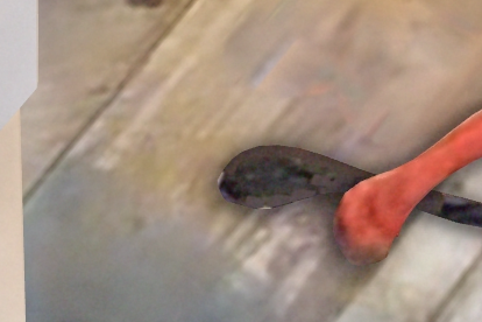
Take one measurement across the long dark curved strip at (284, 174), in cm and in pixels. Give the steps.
Actual span ≈ 6.5 cm
Edges: (217, 180), (361, 169)
Span in the image = √((361 - 217)² + (180 - 169)²) = 144 px
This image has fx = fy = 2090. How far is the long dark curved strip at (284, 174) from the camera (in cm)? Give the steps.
Depth = focal length · actual span / span in the image = 2090 · 6.5 / 144 = 94.3 cm
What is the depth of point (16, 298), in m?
0.24
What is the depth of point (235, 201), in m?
0.92
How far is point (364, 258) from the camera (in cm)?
91.3
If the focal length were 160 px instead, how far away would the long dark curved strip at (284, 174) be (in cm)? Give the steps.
Depth = focal length · actual span / span in the image = 160 · 6.5 / 144 = 7.2 cm
